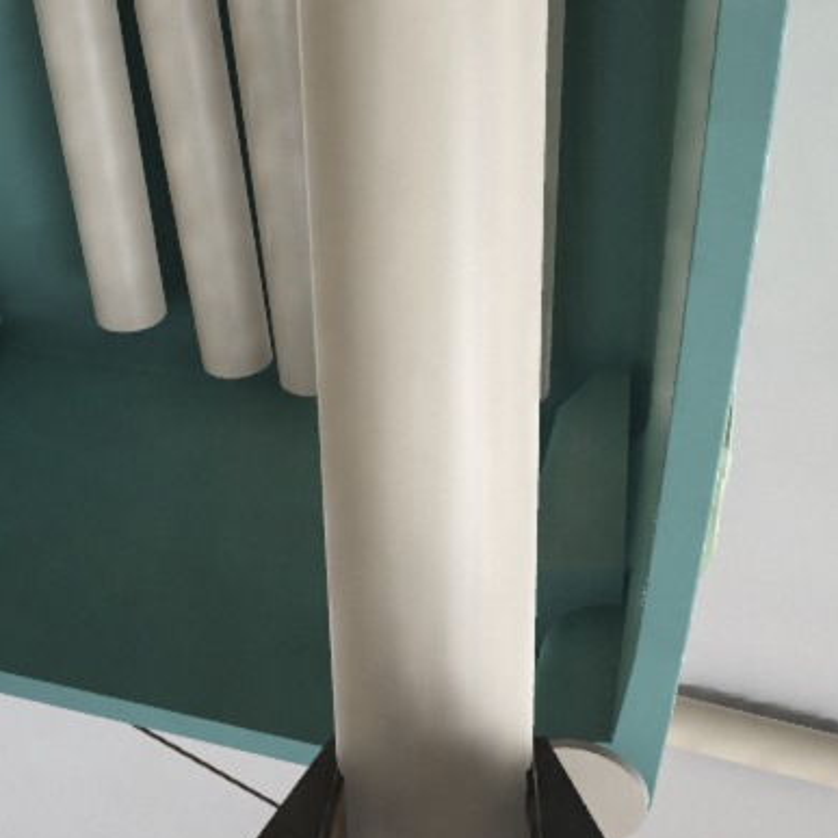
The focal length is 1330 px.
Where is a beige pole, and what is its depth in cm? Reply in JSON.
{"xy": [388, 133], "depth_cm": 7.9}
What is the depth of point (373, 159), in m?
0.08
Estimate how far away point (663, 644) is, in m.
0.20
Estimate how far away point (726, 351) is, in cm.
16.9
